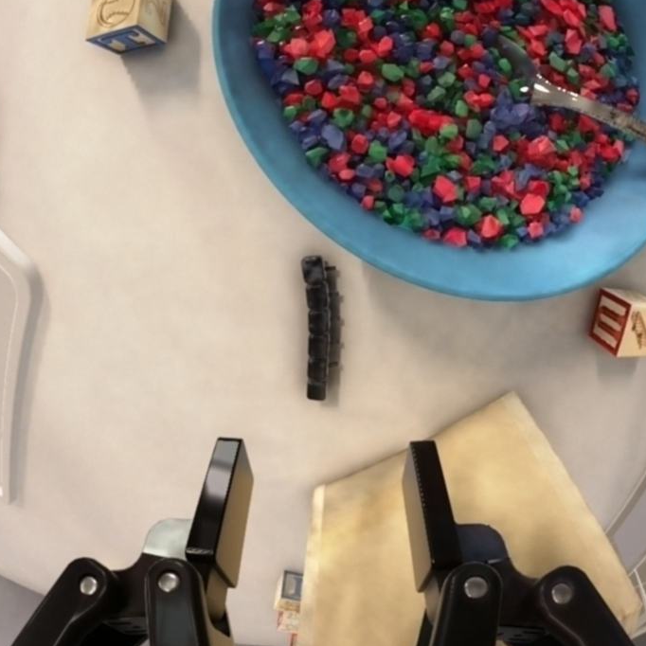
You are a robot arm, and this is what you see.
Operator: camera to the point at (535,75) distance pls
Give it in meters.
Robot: 0.098 m.
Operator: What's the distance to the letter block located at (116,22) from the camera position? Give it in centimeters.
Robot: It's about 10.4 cm away.
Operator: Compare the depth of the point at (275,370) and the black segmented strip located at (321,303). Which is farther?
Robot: The farther one is the point at (275,370).
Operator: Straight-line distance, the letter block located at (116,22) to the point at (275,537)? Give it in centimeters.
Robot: That's roughly 33.5 cm.
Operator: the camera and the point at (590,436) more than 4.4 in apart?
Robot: Yes
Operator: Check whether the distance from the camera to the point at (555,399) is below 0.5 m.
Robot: Yes
